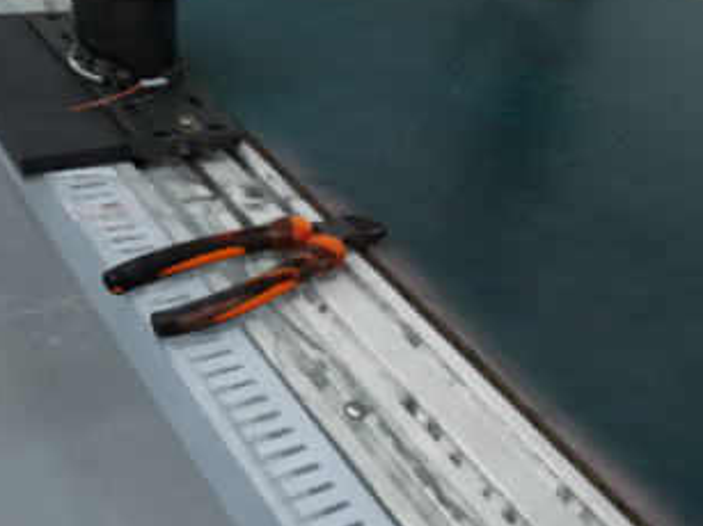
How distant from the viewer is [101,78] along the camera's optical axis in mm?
541

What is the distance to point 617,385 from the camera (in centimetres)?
39.3

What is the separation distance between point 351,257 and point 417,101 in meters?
0.224

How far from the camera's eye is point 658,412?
14.94 inches

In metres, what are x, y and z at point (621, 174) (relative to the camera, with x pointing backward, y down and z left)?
(-0.586, -0.063, -0.197)

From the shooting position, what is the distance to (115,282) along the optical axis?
0.393 metres

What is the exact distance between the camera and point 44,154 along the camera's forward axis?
1.564ft

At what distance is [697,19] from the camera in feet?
3.085

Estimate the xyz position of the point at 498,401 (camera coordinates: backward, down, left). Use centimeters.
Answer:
(-37.5, 6.6, -6.9)

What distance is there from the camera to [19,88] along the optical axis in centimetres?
53.7

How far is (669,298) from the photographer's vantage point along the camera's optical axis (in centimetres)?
46.3

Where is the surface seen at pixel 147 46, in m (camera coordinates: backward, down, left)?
(-0.537, -0.132, 0.125)

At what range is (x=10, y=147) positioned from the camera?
0.482 m
